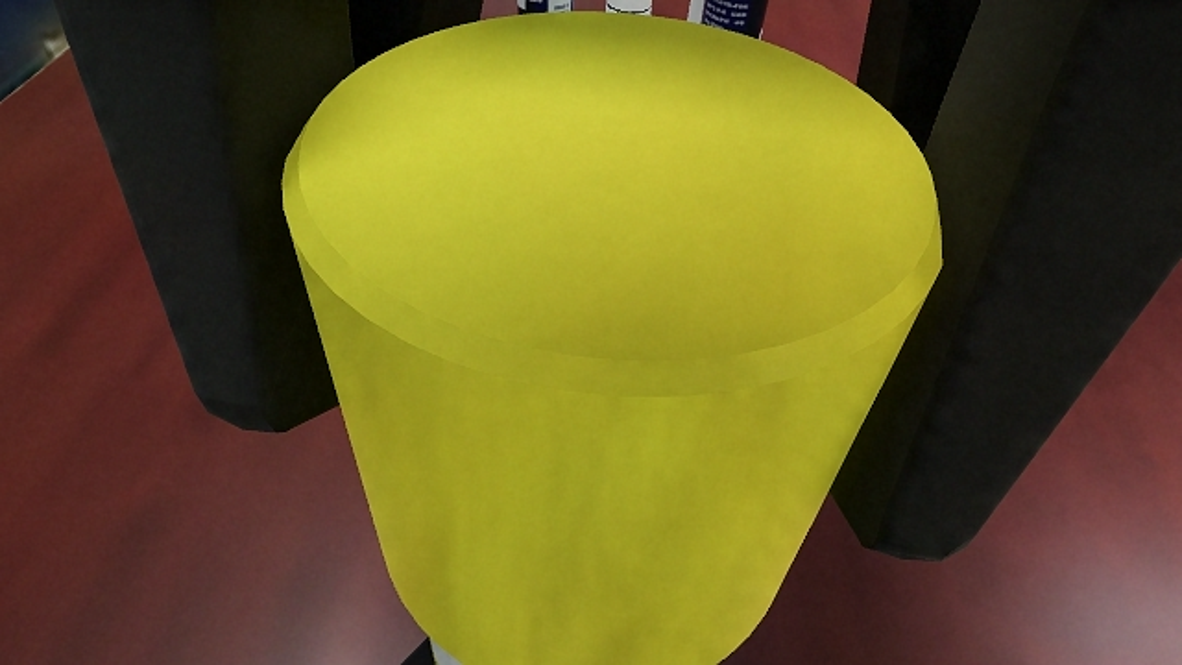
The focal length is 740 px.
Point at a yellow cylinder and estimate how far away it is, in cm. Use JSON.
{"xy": [597, 338], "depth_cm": 2.1}
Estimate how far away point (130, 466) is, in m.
0.202
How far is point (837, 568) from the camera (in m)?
0.193
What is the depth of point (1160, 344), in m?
0.259
